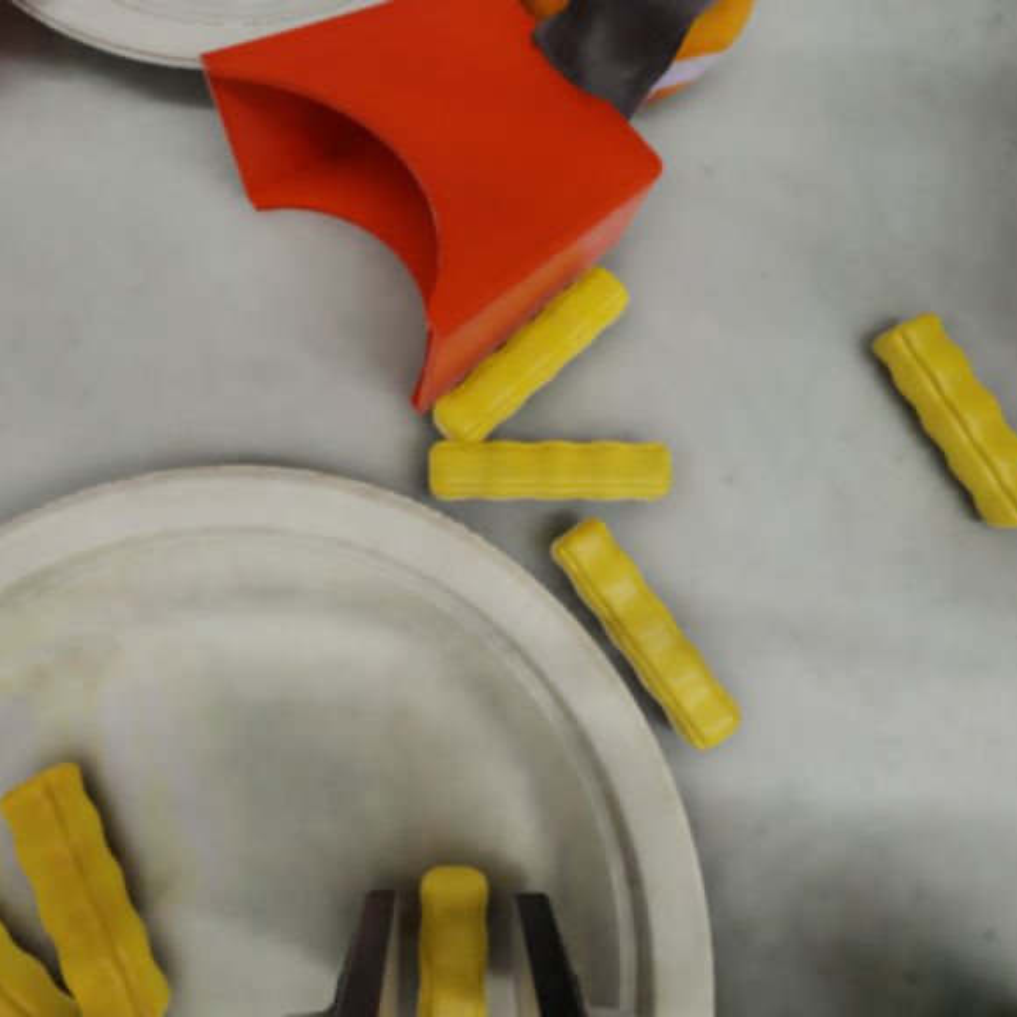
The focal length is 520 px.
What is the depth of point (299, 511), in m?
0.10
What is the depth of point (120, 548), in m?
0.10
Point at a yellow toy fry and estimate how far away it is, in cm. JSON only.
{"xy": [459, 956], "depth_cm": 9.8}
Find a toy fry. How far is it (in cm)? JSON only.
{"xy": [481, 477], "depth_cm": 11.2}
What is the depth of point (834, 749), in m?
0.12
